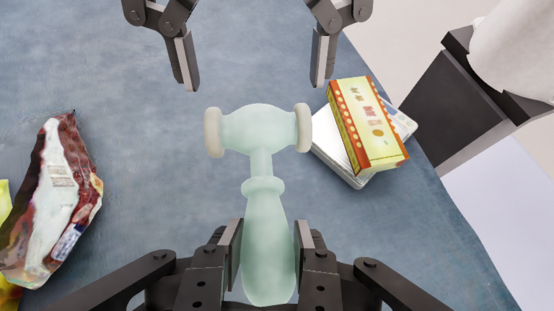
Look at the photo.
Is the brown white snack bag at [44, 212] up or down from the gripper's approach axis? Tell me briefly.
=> Move the gripper down.
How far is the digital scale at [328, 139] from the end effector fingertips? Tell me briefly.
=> It's 19.2 centimeters.
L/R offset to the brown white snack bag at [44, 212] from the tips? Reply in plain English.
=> For the brown white snack bag at [44, 212]: 19.6 centimeters to the left.
